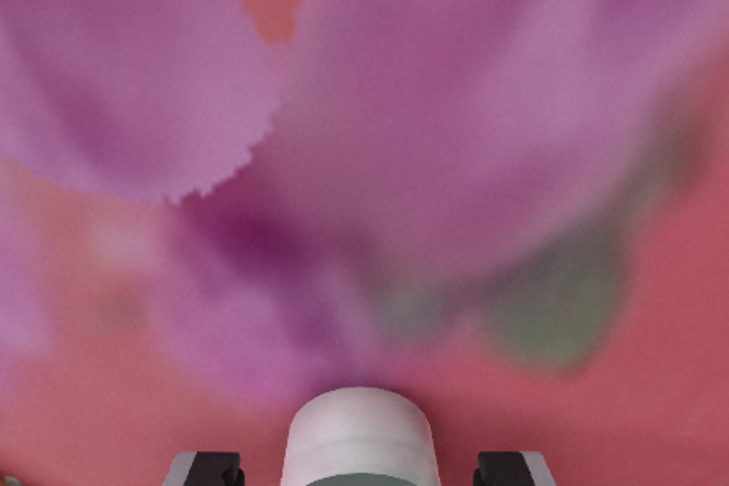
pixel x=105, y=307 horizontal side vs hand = left
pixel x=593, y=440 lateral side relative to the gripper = right
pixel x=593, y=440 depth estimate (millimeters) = 122
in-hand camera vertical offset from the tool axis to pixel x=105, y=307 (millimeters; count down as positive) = -42
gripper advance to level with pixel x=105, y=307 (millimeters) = 11
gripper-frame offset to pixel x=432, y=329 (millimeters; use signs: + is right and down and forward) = 18, -36, 11
